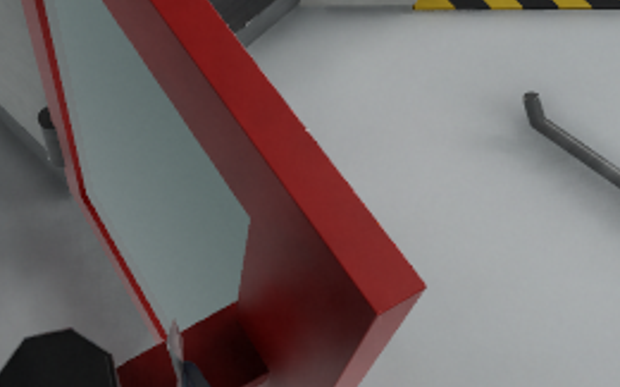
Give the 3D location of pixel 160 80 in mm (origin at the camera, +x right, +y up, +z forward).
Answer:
(-19, 15, 109)

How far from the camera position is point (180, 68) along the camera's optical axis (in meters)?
0.099

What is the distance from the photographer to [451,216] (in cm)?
28.5

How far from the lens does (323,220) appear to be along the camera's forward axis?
0.285 feet

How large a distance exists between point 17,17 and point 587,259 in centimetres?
18.7

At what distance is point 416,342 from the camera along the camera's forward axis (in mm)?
264

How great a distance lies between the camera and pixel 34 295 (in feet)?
0.831

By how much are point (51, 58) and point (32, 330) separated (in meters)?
0.103

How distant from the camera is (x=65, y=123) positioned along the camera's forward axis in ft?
0.669

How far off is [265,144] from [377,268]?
17 mm

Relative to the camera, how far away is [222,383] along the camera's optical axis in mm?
130

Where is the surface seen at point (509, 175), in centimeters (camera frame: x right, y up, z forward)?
(6.2, 0.7, 29.4)

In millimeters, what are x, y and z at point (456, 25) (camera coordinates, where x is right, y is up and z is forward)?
(51, 61, 320)

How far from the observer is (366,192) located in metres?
0.285

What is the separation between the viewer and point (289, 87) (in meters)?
0.299

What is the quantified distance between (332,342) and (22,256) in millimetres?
184
